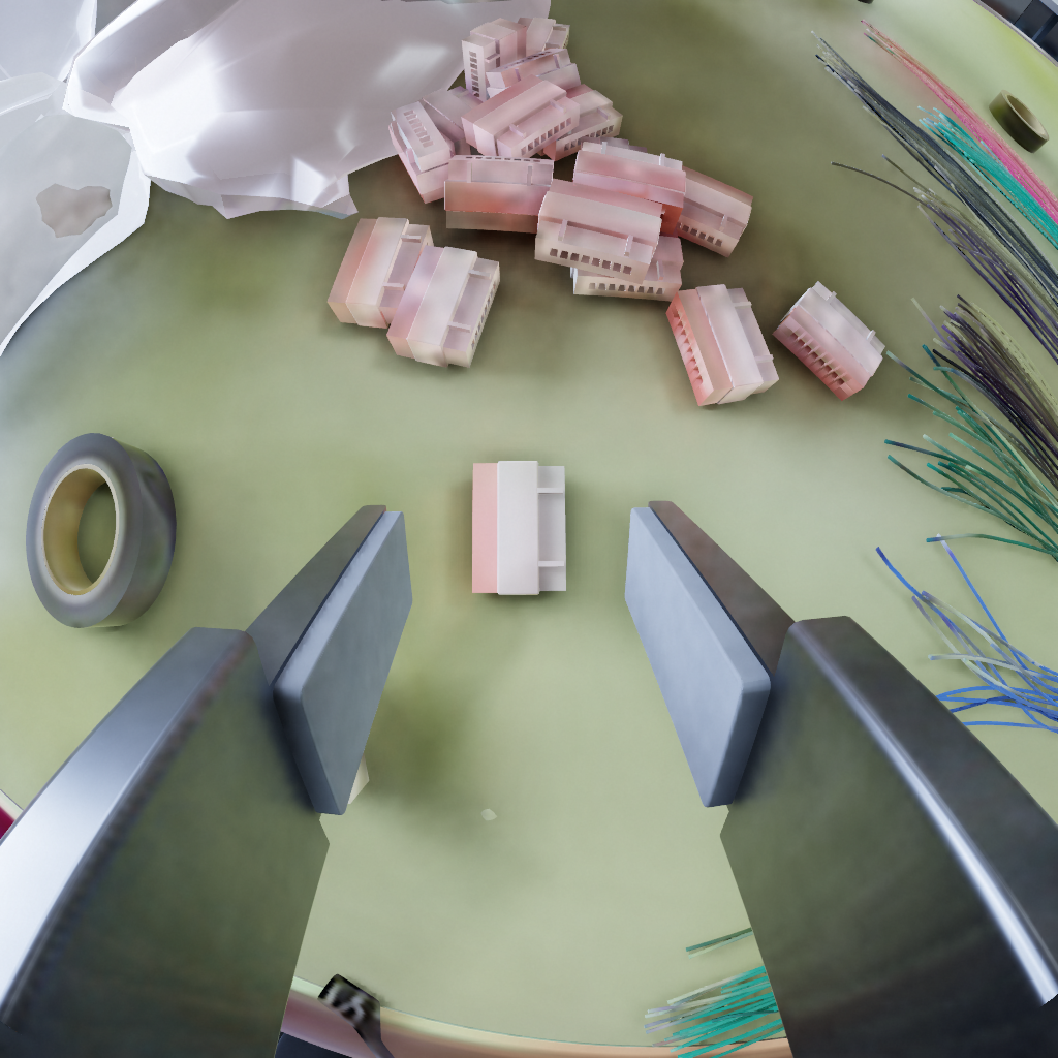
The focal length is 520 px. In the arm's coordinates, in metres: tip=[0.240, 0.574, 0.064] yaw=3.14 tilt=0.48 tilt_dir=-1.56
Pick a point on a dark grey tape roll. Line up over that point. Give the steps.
Dark grey tape roll: at (137, 587)
Going straight down, the gripper lands at: (518, 564)
Gap right in the picture ~ -0.108 m
Gap up in the picture ~ -0.006 m
Picture right, in the arm's axes = (cos(yaw), sin(yaw)) = (cos(3.14), sin(3.14)) = (-1.000, 0.002)
Picture up, in the arm's axes = (-sin(yaw), cos(yaw)) = (-0.002, -1.000)
Move = gap right * picture right + gap up * picture up = -0.108 * (-1.000, 0.002) + (-0.006) * (-0.002, -1.000) = (0.108, 0.006) m
Target = tip + move = (0.240, 0.574) + (0.108, 0.006) = (0.348, 0.580) m
Distance to move = sqrt(0.108**2 + 0.006**2) = 0.108 m
Lined up before the move (within 0.02 m)? 0.108 >= 0.02, so no
